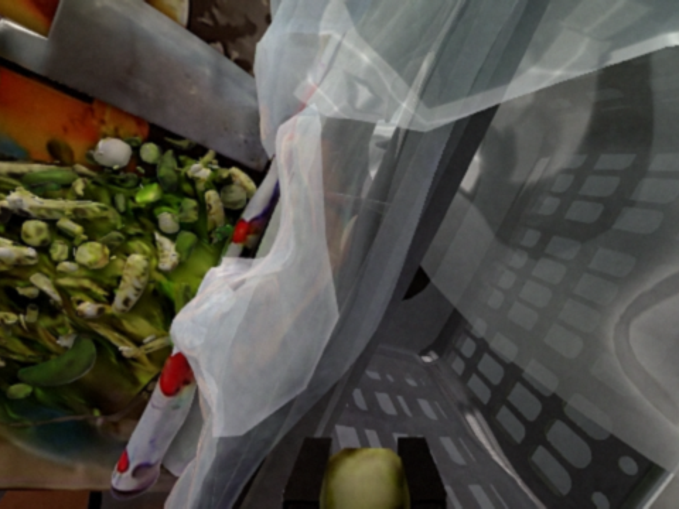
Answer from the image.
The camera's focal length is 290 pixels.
Tell me the distance from the viewpoint to the round vegetable slice located at x=108, y=153.
A) 40.8 cm B) 27.9 cm
B
Is the surface at x=36, y=208 set back farther from the camera than the surface at x=456, y=180?
A) Yes B) No
A
How far away does the cream pepper strip located at x=212, y=221 sit from the point where this was shot?
A) 149.0 cm B) 67.9 cm C) 31.0 cm D) 326.8 cm
C
The cream pepper strip located at x=212, y=221 is how far from the round vegetable slice located at x=108, y=153?
A) 32.7 cm B) 9.8 cm C) 17.9 cm D) 59.9 cm
B
